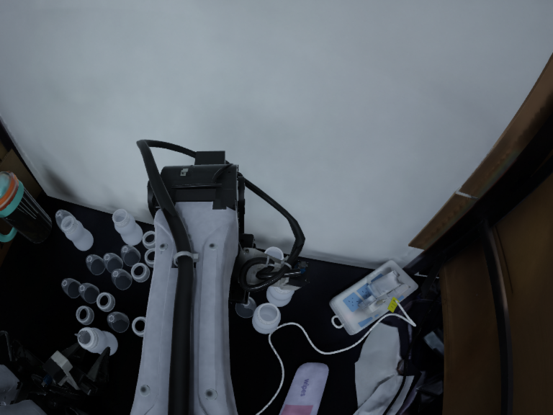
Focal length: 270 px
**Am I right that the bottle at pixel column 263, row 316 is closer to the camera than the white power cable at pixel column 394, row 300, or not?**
No

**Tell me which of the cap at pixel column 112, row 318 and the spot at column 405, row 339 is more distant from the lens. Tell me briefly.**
It's the spot at column 405, row 339.

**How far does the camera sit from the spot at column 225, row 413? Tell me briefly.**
The depth is 99 millimeters.

